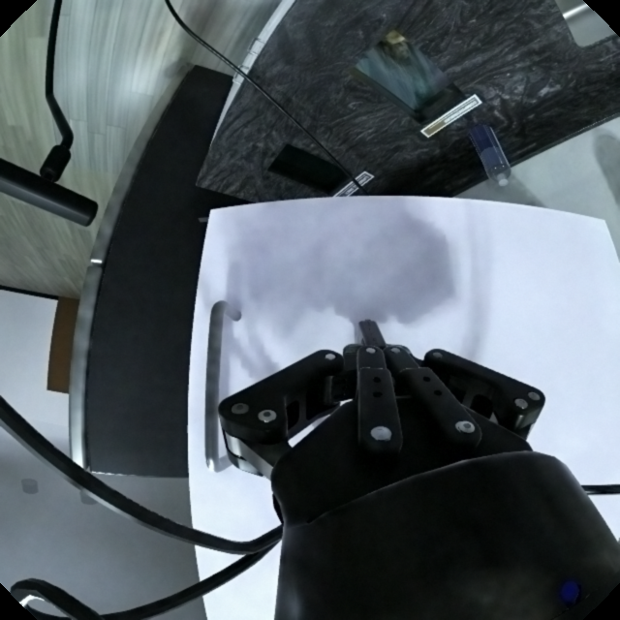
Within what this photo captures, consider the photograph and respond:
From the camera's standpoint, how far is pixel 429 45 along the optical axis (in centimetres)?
35.2

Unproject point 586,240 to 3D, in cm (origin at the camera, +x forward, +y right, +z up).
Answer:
(16.9, 25.6, 6.4)

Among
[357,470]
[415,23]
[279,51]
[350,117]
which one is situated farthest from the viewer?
[350,117]

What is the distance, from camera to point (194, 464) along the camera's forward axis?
0.547ft

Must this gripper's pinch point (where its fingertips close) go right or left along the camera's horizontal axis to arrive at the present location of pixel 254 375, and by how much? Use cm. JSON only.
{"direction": "left", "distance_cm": 7.0}

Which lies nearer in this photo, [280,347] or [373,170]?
[280,347]

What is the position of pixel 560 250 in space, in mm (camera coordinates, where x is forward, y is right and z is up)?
(171, 212, 50)

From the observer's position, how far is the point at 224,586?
0.448 feet

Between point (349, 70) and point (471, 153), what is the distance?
423 millimetres

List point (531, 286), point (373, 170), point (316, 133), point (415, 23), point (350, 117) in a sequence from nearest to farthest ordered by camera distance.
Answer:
point (531, 286)
point (415, 23)
point (350, 117)
point (316, 133)
point (373, 170)

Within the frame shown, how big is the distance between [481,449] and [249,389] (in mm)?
79

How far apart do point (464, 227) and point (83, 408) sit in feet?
2.90

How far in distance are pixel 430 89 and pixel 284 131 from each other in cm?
49.7

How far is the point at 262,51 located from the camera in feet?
1.30

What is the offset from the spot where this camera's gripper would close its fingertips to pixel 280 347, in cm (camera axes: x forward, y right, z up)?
(1.0, -5.3, -0.8)

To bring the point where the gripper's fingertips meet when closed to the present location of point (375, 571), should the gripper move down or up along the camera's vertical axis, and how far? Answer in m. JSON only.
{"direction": "down", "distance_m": 0.020}

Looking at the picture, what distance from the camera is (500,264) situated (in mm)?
176

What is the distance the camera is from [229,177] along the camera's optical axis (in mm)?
793

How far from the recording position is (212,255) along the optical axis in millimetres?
206

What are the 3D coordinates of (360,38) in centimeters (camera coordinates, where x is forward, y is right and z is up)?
(36.3, 9.8, 52.3)

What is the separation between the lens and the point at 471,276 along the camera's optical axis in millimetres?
177

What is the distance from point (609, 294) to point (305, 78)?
2.101ft

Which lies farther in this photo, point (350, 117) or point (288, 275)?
point (350, 117)

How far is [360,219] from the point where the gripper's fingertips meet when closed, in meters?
0.09

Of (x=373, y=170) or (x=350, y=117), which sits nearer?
(x=350, y=117)

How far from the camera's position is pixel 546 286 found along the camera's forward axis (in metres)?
0.17

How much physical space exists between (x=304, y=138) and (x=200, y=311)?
2.099 ft
